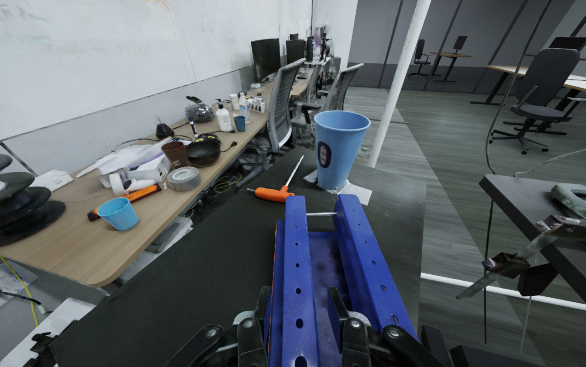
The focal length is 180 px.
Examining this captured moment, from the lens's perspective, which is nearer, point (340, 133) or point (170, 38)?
point (340, 133)

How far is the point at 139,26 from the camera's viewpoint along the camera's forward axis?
1.020 metres

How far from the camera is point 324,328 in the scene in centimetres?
19.4

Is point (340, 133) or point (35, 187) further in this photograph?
point (35, 187)

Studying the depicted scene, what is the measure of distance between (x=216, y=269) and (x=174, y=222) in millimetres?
1088

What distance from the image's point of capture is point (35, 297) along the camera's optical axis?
803 millimetres

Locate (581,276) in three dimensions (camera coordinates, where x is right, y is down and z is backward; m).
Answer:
(0.366, 0.117, -0.232)

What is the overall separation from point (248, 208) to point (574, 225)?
0.453 m

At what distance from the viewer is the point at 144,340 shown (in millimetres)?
187

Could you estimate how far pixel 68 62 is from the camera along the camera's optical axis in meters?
0.784

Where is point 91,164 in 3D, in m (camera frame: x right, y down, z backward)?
(-0.972, -0.092, -0.884)

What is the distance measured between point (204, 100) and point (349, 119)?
163.4cm

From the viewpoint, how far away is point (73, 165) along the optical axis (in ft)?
2.797

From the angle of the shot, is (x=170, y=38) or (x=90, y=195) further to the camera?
(x=170, y=38)

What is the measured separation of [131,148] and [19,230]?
1.324 ft

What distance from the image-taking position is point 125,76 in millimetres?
993

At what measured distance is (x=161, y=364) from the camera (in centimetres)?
17.3
